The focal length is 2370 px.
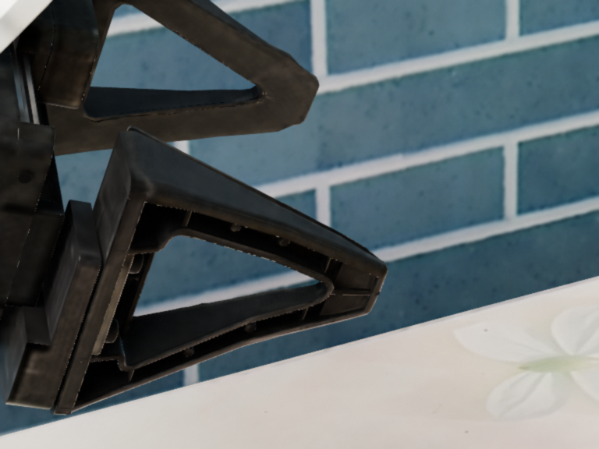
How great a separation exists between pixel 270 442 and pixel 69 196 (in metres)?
0.135

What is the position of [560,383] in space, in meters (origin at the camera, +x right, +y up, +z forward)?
(0.098, -0.060, 0.893)

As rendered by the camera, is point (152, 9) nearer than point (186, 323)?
No

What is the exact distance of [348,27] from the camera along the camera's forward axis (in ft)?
3.134

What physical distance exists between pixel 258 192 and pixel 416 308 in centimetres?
48.9

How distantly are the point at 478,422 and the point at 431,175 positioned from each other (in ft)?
0.535

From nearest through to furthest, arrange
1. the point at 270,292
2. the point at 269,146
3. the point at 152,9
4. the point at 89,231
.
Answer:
the point at 89,231
the point at 270,292
the point at 152,9
the point at 269,146

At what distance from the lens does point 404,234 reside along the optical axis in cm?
100.5

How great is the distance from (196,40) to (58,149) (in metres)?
0.048

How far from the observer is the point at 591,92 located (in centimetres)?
102.6

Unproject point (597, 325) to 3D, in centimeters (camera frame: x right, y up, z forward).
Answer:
(11.8, -4.0, 93.9)

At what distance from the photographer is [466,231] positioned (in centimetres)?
102.0

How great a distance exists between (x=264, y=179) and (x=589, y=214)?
0.551ft

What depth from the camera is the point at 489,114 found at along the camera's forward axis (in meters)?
1.004

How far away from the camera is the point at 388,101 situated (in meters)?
0.977

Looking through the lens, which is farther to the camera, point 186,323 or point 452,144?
point 452,144

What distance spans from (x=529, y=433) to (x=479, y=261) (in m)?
0.182

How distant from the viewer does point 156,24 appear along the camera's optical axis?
0.913 meters

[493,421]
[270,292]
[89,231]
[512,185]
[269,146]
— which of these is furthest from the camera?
[512,185]

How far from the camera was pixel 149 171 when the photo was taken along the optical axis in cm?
51.0

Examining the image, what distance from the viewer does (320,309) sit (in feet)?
1.838

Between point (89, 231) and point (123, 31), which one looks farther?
point (123, 31)

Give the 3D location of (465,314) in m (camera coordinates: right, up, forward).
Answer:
(0.067, -0.036, 0.954)
